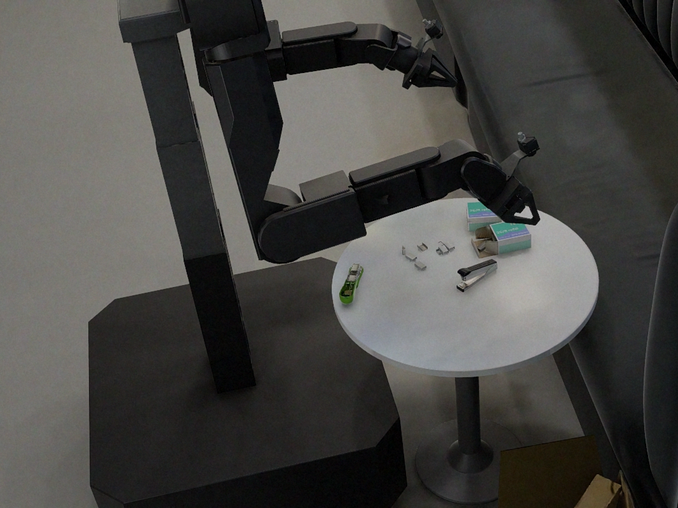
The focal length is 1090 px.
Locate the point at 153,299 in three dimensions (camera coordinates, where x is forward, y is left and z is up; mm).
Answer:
(2496, 422, -103)

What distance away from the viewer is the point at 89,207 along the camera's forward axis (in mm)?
3245

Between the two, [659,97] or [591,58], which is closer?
[659,97]

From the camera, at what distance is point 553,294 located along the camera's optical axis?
77.24 inches

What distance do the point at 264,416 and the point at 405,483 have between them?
12.96 inches

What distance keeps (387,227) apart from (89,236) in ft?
4.128

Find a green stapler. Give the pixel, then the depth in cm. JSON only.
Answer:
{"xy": [352, 283], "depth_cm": 202.2}

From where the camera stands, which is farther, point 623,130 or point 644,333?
point 623,130

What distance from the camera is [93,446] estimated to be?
216.1 cm

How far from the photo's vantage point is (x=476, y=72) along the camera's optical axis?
283.5 cm

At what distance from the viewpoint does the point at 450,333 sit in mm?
1913

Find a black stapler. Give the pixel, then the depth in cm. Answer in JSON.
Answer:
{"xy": [472, 274], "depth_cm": 198.9}

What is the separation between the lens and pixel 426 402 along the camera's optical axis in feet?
8.223

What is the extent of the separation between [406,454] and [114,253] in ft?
3.650

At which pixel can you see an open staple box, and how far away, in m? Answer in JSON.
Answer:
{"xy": [510, 235], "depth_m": 2.054}

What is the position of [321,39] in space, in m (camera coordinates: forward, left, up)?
(2.148, 0.034, 0.422)

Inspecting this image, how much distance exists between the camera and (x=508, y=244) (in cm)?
205.4

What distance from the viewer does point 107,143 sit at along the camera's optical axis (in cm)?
351.0

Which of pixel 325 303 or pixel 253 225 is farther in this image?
pixel 325 303

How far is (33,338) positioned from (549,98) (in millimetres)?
1432
